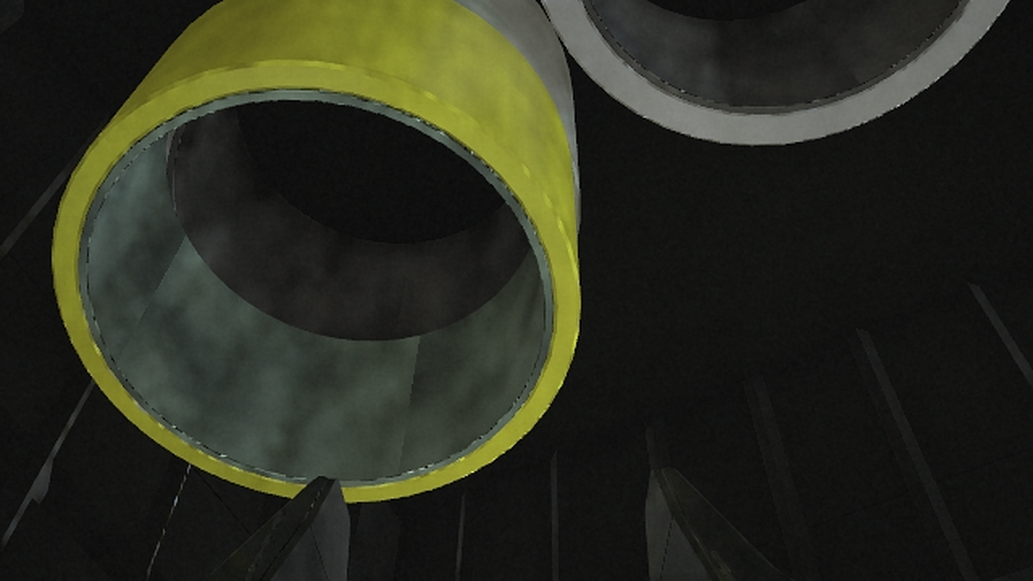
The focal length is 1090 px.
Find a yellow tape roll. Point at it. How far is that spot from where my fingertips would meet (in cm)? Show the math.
Where the fingertips would meet: at (491, 462), depth ≈ 13.9 cm
Yellow tape roll: at (136, 344), depth ≈ 19.8 cm
Forward = object depth − fingertip depth = 19.8 − 13.9 = 5.9 cm
Right of the fingertips ≈ -6.6 cm
Down from the fingertips ≈ -1.2 cm
Distance = √(forward² + right² + down²) = √(5.9² + (-6.6)² + (-1.2)²) = 8.9 cm
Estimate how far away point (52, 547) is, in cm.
20.2
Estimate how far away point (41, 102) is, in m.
0.251
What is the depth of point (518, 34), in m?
0.222
